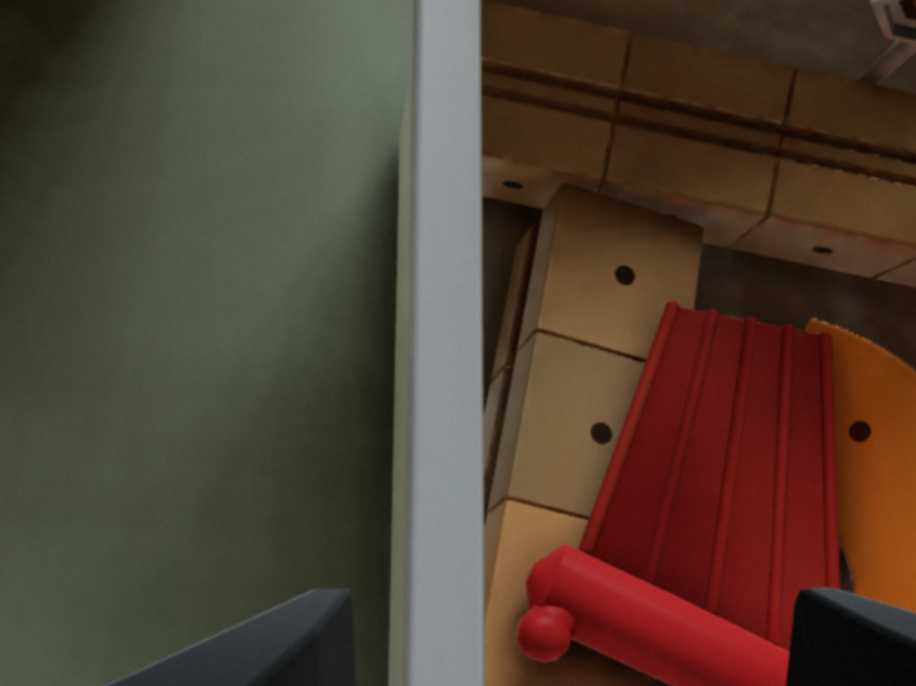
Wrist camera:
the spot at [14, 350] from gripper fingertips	19 centimeters
